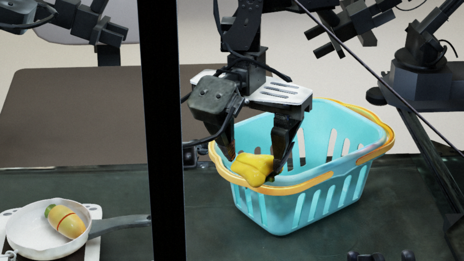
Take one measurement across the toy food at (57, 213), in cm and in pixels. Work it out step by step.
Real size ≈ 3.2 cm
Opposite edges: (49, 223), (65, 206)
Size in the image = sqrt((65 - 49)^2 + (223 - 206)^2) = 23 px
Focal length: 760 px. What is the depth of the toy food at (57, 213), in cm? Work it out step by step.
Depth = focal length * real size / size in the image = 760 * 3.2 / 23 = 105.7 cm
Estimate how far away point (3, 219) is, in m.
1.116
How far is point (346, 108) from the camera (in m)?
1.224
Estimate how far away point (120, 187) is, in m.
1.249
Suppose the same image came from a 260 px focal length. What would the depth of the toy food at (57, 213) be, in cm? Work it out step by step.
Depth = focal length * real size / size in the image = 260 * 3.2 / 23 = 36.2 cm
